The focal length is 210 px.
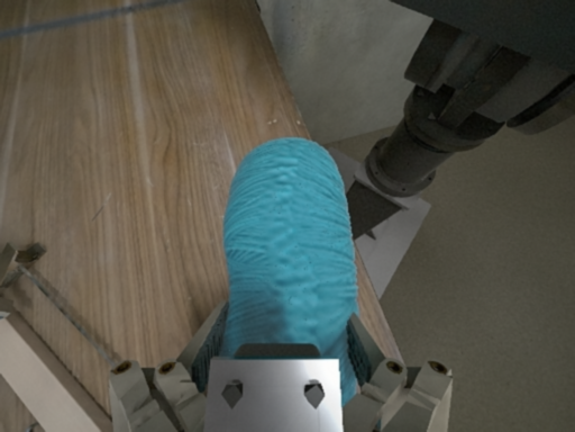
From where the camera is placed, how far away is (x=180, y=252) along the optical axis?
0.756ft

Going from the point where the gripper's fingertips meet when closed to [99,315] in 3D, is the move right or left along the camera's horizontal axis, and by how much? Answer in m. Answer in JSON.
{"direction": "left", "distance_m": 0.191}

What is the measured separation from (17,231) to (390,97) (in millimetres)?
1372

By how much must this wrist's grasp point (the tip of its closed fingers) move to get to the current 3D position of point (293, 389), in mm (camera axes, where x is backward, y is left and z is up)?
(120, -4, 34)

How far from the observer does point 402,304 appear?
1009 millimetres

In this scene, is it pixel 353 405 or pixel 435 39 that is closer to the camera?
pixel 353 405

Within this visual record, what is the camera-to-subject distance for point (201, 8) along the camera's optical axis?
36.4 cm

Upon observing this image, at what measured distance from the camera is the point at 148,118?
0.289 m

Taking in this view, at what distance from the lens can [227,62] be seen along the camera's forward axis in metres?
0.322

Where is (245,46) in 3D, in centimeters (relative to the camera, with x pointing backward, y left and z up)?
(-33.3, 6.8, 27.4)

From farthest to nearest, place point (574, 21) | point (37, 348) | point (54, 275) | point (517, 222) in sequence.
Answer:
point (517, 222)
point (54, 275)
point (37, 348)
point (574, 21)

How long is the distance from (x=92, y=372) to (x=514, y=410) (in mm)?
1504

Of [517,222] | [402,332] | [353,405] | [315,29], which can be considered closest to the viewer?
[353,405]

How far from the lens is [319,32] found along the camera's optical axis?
2.289ft

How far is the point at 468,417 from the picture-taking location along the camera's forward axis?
0.869 metres

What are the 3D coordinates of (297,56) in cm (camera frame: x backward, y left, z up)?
(-75.1, -3.5, 58.2)

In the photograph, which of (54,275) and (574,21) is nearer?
(574,21)

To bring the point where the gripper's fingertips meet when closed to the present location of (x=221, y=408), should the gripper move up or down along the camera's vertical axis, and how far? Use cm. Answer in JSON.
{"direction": "up", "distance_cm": 3.1}

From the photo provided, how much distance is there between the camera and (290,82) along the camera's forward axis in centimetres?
83.9

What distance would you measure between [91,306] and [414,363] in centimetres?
120.8

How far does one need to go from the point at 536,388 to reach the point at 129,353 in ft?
5.103

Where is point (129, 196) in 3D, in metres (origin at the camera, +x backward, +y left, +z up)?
(-0.252, 0.194, 0.024)

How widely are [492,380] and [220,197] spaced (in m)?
1.406

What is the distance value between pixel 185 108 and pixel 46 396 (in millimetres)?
338

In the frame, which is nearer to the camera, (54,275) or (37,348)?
(37,348)

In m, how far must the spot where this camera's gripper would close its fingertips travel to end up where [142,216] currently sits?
0.201

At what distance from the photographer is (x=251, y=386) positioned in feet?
0.137
